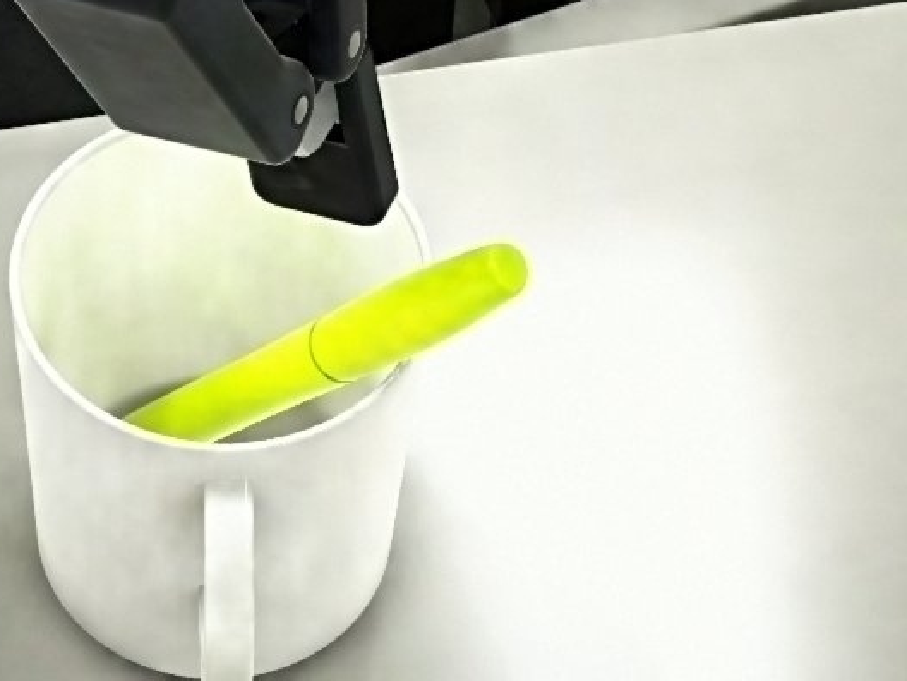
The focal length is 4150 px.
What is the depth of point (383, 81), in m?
0.834
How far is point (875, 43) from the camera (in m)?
0.845
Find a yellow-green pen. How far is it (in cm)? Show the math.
Position in the image: (232, 386)
Opposite edges: (221, 367), (250, 425)
Apparent size = sqrt((250 - 221)^2 + (425 - 367)^2) = 65 px
Actual size ≈ 1.1 cm
Distance = focal length * actual size / apparent size = 4150 * 1.1 / 65 = 70.2 cm
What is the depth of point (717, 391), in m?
0.790
